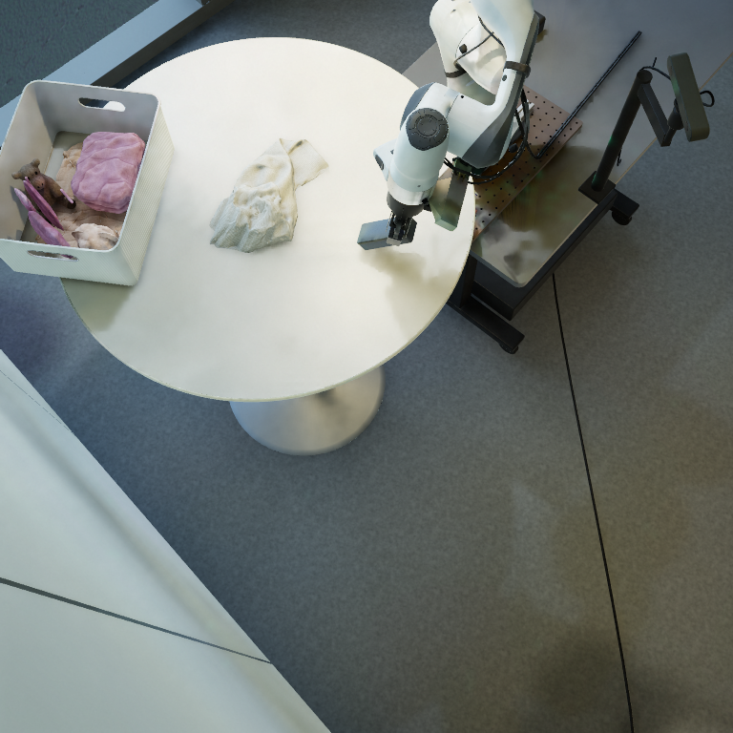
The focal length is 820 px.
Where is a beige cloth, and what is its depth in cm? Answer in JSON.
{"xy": [263, 222], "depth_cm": 169.7}
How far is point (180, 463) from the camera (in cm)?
268.0
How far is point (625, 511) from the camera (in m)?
2.604
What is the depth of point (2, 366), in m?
2.353
